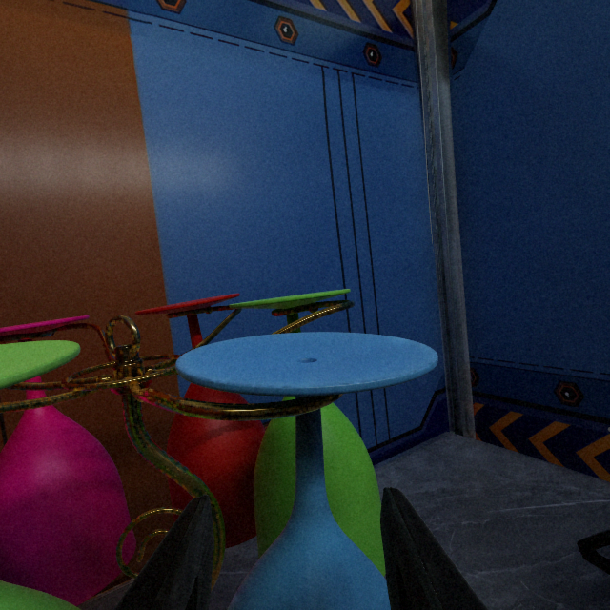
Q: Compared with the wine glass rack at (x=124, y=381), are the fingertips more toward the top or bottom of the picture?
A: bottom
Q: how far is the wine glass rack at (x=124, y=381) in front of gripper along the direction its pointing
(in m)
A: 0.071
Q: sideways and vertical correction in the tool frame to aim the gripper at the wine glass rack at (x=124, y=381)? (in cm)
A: 7.3 left and 1.3 down
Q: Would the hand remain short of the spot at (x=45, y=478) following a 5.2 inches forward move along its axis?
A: no
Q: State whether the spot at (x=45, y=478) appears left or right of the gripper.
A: left
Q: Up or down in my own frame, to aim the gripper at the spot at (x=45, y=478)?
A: down
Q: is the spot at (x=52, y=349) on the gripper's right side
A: no
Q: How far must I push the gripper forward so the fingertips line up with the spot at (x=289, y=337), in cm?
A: 6.1
